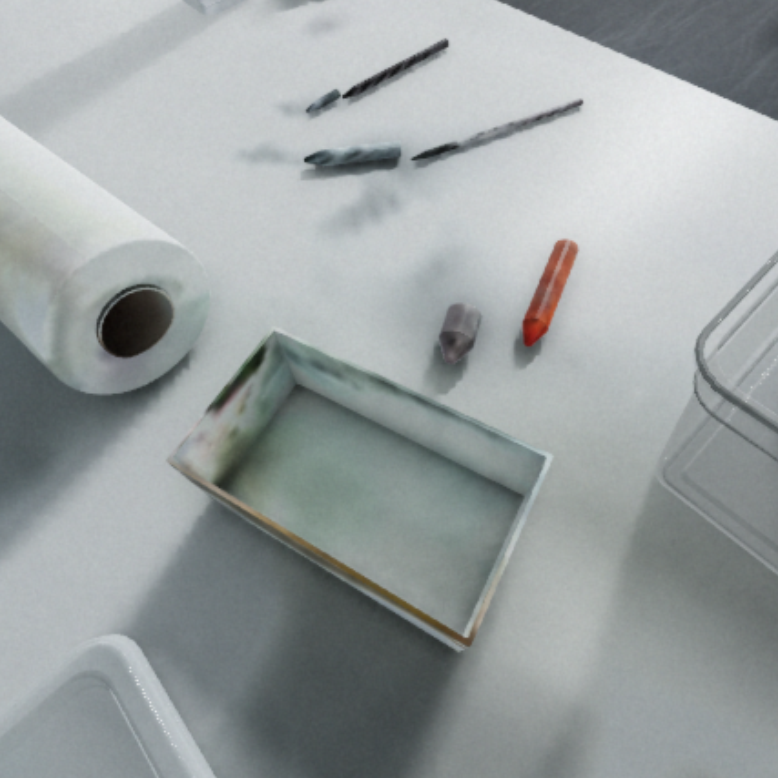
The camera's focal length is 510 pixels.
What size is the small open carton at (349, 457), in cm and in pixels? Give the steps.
Actual size: about 15.8 cm
Edge pixels: (227, 381), (509, 556)
Size in pixels = sqrt((509 - 227)^2 + (556 - 381)^2) = 332 px
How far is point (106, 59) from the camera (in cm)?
52.0
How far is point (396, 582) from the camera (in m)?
0.249
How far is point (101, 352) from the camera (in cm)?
27.4
